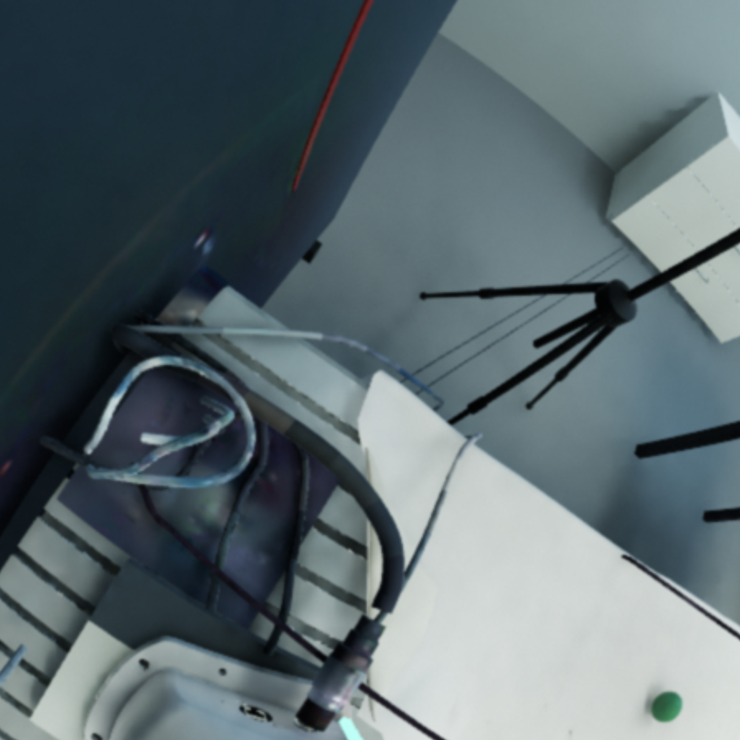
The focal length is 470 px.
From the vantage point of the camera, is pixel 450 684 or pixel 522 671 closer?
pixel 450 684

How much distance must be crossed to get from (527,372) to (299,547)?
668 mm

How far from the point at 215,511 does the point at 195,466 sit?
37 mm

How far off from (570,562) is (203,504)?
0.36 m

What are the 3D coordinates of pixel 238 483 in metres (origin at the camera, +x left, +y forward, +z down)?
(0.101, 0.343, 0.088)

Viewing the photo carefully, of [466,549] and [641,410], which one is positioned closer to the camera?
[466,549]

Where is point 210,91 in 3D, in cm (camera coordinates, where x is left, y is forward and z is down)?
(9.6, 23.7, -16.8)

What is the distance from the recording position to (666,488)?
5.074ft

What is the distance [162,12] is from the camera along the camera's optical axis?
0.481 feet

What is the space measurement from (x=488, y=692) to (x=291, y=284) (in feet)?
3.49

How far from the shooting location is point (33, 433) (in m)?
0.30

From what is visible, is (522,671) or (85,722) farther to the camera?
(522,671)

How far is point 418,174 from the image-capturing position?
4.901 ft

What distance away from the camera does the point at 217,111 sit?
26.3 centimetres

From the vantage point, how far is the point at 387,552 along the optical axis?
0.959 ft

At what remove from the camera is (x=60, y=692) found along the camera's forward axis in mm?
232

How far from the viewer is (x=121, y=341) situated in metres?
0.32

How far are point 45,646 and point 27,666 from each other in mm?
36

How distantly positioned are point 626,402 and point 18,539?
1.79 m

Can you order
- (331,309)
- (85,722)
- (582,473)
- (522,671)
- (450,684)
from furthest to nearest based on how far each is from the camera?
(582,473) > (331,309) > (522,671) > (450,684) > (85,722)

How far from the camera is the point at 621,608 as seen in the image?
43.9 cm

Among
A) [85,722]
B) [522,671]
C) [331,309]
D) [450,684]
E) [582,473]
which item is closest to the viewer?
[85,722]

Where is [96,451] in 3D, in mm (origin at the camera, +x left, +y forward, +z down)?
(207, 310, 64)
